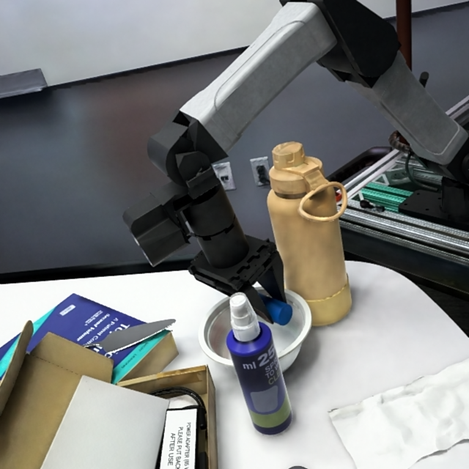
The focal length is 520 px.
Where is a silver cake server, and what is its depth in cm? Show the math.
Position in the image: (133, 335)
Opposite edges: (101, 346), (174, 318)
Span in pixels = √((174 − 101)² + (346 − 318)²) = 78 px
Physical span ≈ 11.4 cm
Depth = focal length × physical span / span in pixels = 520 × 11.4 / 78 = 76.0 cm
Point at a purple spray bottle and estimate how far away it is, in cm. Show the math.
Position in the image: (269, 400)
Opposite edges: (239, 381), (281, 370)
Span in pixels = √((281 − 239)² + (381 − 370)²) = 43 px
Physical span ≈ 4.9 cm
Depth = focal length × physical span / span in pixels = 520 × 4.9 / 43 = 59.3 cm
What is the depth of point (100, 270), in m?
2.435
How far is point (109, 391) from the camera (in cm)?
63.7
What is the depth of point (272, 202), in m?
0.673
